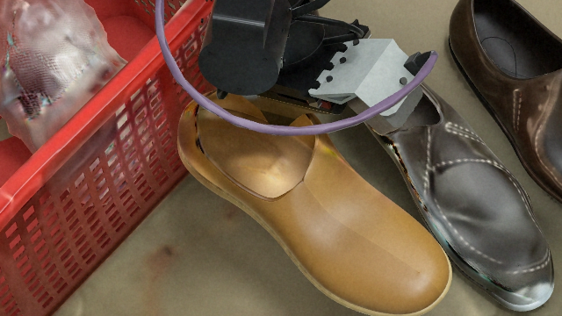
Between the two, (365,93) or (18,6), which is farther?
(18,6)

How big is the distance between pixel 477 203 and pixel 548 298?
0.336ft

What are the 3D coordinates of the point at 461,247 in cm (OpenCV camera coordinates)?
(15.5, 7.7, 124.5)

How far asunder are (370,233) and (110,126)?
0.23 meters

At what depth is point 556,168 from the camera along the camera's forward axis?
1294 millimetres

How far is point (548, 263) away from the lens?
1238 mm

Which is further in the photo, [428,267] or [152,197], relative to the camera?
[152,197]

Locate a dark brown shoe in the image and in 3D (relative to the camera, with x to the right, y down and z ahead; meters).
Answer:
[463, 199], at (0.159, 0.036, 1.265)

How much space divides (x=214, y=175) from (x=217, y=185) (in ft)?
0.07

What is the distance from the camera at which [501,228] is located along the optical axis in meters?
1.25

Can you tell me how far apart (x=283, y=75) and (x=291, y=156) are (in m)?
0.12

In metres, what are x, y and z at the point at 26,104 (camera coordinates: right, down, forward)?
(-0.224, -0.048, 1.278)

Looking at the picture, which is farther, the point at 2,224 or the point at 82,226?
the point at 82,226

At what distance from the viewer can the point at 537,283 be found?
48.23 inches

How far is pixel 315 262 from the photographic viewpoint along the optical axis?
1146 millimetres

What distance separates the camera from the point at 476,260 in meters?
1.24

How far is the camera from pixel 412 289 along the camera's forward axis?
1.12 metres

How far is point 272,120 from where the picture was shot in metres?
1.20
